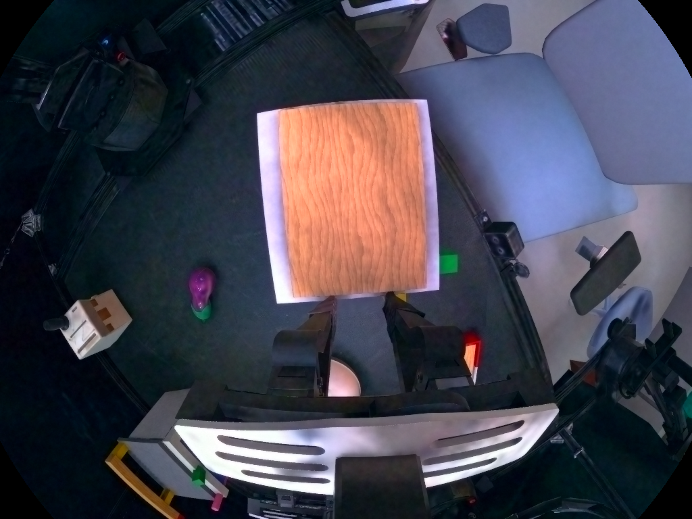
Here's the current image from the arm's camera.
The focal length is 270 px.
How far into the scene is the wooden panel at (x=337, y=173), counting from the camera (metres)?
around 0.160 metres

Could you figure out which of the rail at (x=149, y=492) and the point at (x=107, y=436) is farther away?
the point at (x=107, y=436)

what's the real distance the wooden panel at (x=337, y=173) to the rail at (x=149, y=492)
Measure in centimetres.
around 55.3 centimetres

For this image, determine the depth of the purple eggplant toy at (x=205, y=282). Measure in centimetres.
around 32.8 centimetres

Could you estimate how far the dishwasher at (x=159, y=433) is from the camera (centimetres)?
around 27.8 centimetres

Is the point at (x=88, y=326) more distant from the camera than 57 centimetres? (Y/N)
N

